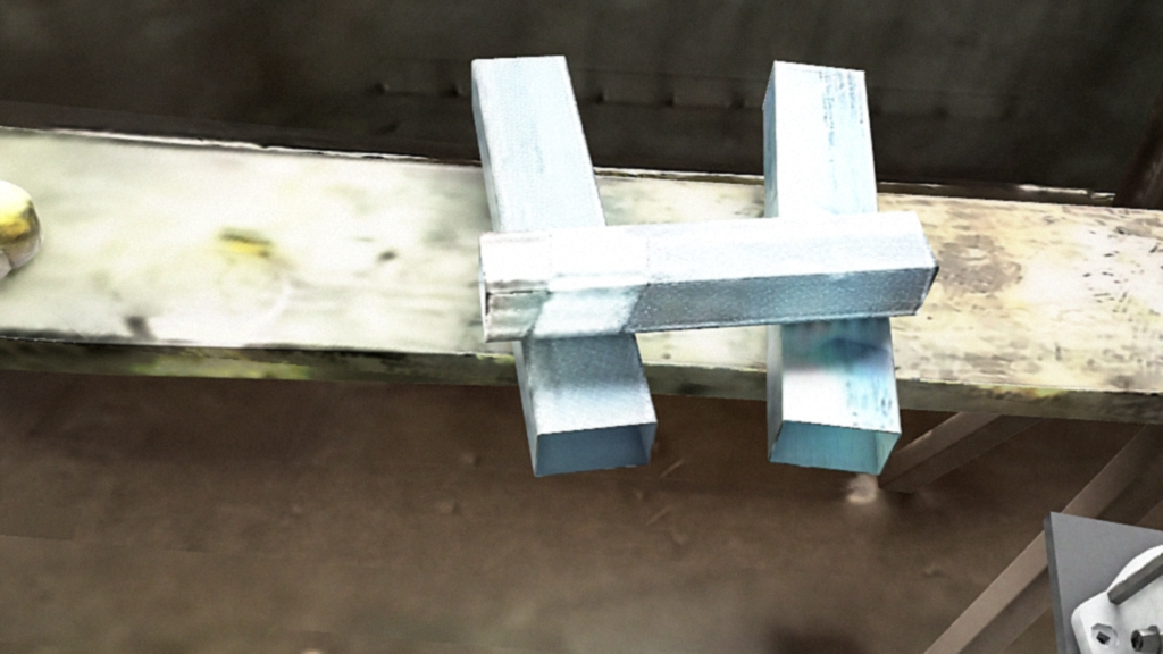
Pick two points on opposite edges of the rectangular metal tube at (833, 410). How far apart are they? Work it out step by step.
Real size ~ 9.9 cm
Edges: (831, 321), (835, 470)
Apparent size = sqrt((835 - 831)**2 + (470 - 321)**2) = 149 px
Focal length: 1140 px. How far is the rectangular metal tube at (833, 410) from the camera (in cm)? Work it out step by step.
Distance = focal length * real size / apparent size = 1140 * 9.9 / 149 = 75.7 cm
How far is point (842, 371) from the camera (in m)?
0.741
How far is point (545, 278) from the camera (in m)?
0.707
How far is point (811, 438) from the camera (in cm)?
76.6
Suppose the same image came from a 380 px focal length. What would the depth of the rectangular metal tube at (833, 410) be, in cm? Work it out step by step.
Distance = focal length * real size / apparent size = 380 * 9.9 / 149 = 25.2 cm
